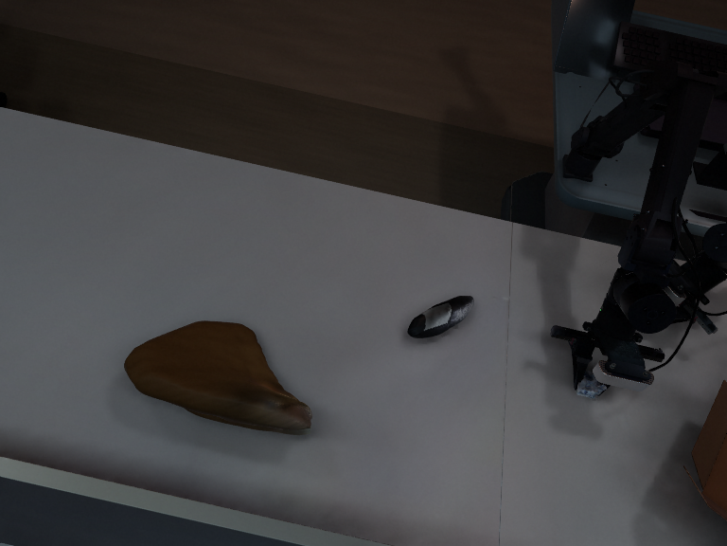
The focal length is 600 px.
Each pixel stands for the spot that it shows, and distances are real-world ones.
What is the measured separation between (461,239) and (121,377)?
616 millimetres

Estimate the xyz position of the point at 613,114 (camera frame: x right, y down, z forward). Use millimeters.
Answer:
(439, -278, 1056)

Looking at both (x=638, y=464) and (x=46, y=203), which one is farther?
(x=46, y=203)

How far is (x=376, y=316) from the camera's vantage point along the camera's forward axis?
983 millimetres

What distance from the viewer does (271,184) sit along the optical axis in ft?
3.681

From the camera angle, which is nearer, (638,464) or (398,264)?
(638,464)

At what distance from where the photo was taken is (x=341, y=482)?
820mm

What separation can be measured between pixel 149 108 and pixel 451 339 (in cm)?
177.1

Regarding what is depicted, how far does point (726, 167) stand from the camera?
1.252 m

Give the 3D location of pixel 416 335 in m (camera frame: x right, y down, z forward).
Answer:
(0.082, 0.097, 0.938)

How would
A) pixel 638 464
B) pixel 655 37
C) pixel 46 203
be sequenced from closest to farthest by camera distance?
pixel 638 464 → pixel 46 203 → pixel 655 37

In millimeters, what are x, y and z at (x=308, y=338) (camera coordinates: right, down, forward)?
(-87, 103, 942)

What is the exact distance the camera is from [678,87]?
0.838 meters

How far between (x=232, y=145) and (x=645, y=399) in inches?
67.17

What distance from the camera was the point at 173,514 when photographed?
0.451 m

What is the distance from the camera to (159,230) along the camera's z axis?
40.41 inches

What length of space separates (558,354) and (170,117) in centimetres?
180.1

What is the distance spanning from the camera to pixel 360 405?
0.888 metres

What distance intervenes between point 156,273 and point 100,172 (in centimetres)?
25.2

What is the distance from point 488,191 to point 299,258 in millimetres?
1379

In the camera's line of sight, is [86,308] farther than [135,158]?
No

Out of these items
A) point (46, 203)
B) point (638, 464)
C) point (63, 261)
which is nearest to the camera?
point (638, 464)

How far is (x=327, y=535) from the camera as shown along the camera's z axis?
0.456 metres
